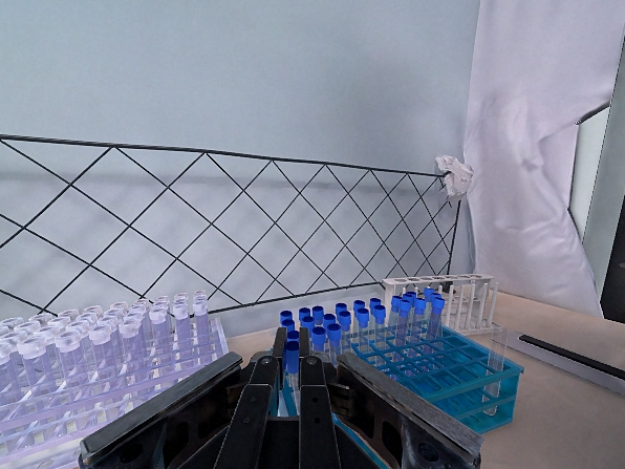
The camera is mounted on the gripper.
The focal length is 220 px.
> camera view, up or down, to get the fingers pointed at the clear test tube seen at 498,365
down
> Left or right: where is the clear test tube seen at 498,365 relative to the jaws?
right
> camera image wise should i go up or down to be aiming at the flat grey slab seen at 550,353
down
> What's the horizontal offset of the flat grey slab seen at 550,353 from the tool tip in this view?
39.0 cm to the right
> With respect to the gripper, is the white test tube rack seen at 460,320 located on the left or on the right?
right
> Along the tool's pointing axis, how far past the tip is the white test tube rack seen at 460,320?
26.6 cm
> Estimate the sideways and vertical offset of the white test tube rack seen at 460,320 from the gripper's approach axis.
32.4 cm to the right and 11.0 cm down
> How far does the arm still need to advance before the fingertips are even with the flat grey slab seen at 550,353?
16.5 cm
